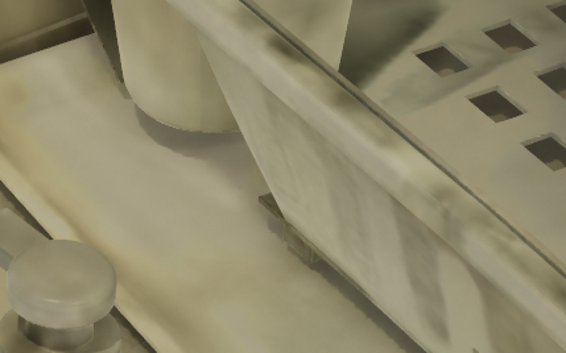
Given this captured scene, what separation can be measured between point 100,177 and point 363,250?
0.411 feet

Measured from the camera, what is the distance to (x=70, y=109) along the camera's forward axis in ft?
3.711

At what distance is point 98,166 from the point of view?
1.108m

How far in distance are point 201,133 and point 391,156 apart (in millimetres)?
221

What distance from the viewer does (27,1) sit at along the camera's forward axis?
1.136 metres

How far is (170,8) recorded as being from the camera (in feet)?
3.479

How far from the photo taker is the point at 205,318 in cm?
105.2

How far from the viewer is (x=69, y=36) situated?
1160 mm

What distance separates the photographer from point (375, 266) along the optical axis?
1016 millimetres

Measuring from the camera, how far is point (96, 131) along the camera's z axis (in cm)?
112.3

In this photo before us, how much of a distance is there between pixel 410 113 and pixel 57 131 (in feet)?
0.403

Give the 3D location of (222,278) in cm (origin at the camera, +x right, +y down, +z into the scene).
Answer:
(-2.0, 3.4, 106.8)

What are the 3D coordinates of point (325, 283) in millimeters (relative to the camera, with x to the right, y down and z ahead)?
(14, 36, 1071)

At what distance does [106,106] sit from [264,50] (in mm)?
193

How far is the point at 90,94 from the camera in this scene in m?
1.140

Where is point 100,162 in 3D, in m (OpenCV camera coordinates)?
(-0.063, -0.005, 1.109)

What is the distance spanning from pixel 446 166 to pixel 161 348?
0.153 m
